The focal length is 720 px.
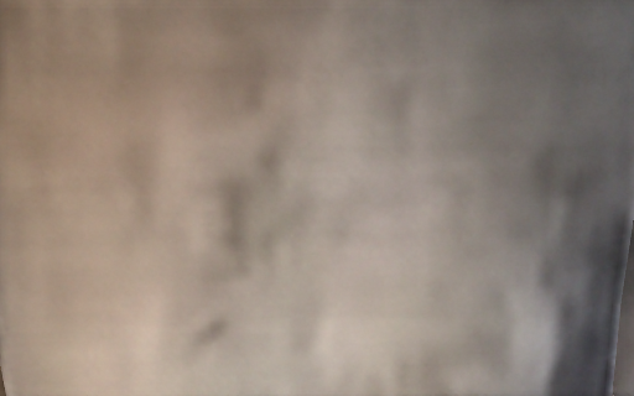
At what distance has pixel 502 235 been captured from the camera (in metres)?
0.071

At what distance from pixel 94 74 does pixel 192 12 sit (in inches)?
0.43

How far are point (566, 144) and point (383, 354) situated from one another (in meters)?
0.028

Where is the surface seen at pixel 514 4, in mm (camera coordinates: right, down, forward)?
(18, -17, 64)

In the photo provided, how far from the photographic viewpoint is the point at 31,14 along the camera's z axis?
0.212ft

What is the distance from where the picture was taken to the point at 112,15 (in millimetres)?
65

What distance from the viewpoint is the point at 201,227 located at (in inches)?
2.80

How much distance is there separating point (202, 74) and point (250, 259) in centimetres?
1.9

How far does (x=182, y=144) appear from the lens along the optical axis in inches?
2.69

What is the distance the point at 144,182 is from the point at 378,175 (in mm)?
23

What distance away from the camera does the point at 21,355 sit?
0.248 feet

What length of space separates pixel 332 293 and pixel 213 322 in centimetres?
1.3

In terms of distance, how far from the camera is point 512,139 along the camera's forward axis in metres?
0.068

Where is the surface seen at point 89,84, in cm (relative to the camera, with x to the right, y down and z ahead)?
(-2.1, -1.0, 6.7)

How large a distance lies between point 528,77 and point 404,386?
0.035 metres

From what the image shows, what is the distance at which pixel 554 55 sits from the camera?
6.6 centimetres

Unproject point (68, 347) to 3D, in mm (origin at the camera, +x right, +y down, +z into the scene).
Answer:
(-26, 16, 75)

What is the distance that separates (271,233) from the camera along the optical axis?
0.071m
